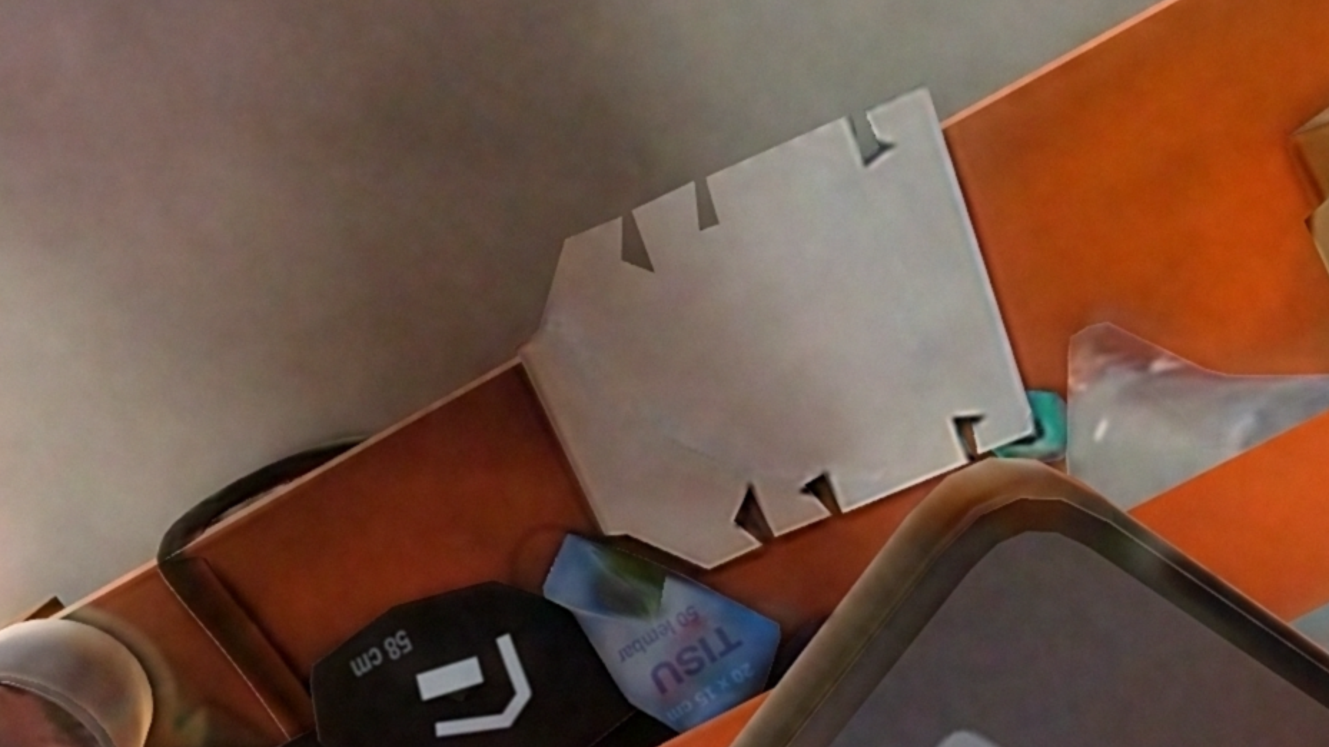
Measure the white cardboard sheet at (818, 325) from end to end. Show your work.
True span: about 35.4 cm
Edge pixels: (558, 436), (981, 257)
Span in pixels = sqrt((981 - 558)^2 + (436 - 257)^2) = 459 px
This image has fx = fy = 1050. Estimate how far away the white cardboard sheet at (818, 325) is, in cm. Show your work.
Distance from the camera = focal length * true span / span in pixels = 1050 * 35.4 / 459 = 81.0 cm
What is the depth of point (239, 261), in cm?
93.1
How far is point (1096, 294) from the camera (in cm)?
82.4
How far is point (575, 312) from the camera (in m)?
0.802
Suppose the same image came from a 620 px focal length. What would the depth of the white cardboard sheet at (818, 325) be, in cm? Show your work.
Distance from the camera = focal length * true span / span in pixels = 620 * 35.4 / 459 = 47.8 cm
